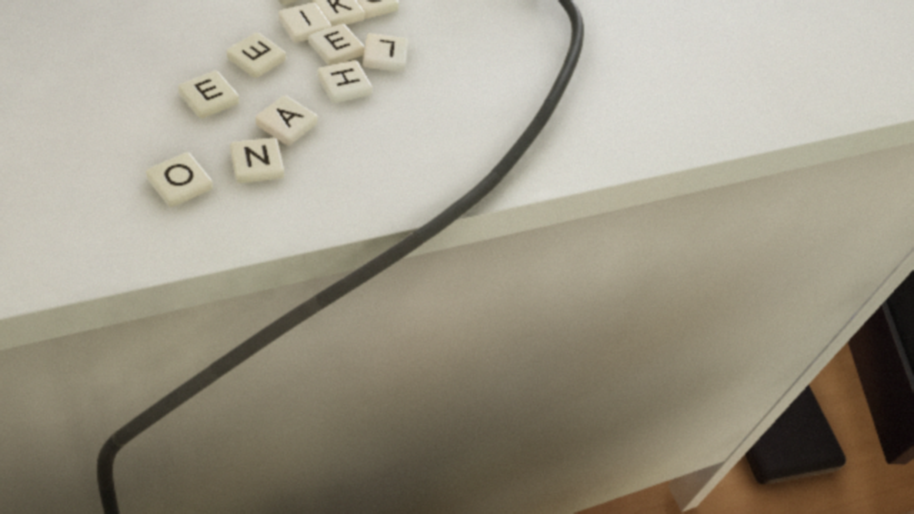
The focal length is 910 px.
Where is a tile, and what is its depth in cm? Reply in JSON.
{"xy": [274, 120], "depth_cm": 38.0}
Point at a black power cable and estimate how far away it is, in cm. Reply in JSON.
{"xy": [534, 126], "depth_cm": 39.1}
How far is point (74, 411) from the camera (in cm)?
39.2
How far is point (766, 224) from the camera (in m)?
0.50
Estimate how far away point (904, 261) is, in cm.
61.8
